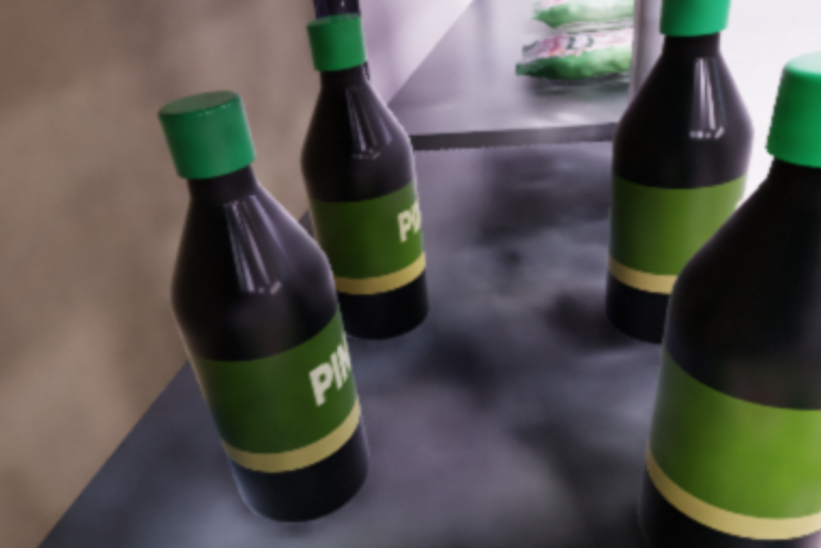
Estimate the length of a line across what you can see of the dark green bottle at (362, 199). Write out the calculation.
Physical size ≈ 17.2 cm
Endpoints: (342, 68), (384, 339)
Size in pixels = sqrt((384 - 342)^2 + (339 - 68)^2) = 274 px
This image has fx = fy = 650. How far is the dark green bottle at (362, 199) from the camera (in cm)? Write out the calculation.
Distance = focal length * physical size / size in pixels = 650 * 17.2 / 274 = 40.8 cm
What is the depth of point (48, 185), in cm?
35.3
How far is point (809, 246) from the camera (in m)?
0.19
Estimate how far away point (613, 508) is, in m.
0.31
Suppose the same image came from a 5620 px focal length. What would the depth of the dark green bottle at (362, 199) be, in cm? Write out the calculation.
Distance = focal length * physical size / size in pixels = 5620 * 17.2 / 274 = 352.8 cm
